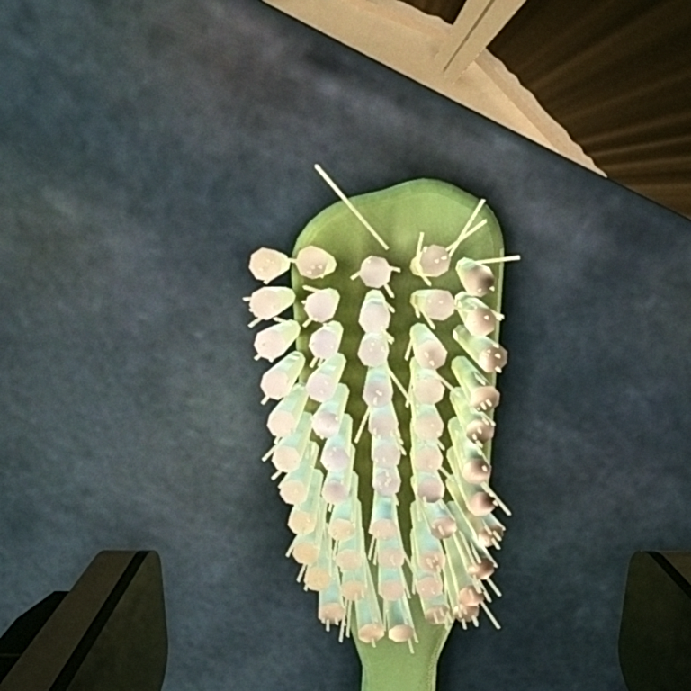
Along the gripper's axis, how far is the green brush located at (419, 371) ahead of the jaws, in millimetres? 6 mm along the approach axis.
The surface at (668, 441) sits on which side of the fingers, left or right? Looks like right.
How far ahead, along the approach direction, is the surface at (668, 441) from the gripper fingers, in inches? Looks like 0.9 in.
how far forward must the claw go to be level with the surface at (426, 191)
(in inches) 0.6 in or so.
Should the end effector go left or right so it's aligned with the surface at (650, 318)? Hmm, right.
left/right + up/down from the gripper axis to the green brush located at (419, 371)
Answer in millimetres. Shift 3 mm to the right and 33 mm up.
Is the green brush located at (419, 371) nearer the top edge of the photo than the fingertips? Yes.
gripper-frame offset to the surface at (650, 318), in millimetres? Using the gripper's own axes, the move from the fingertips to the surface at (650, 318) is 44 mm to the right, 37 mm up and 23 mm forward.
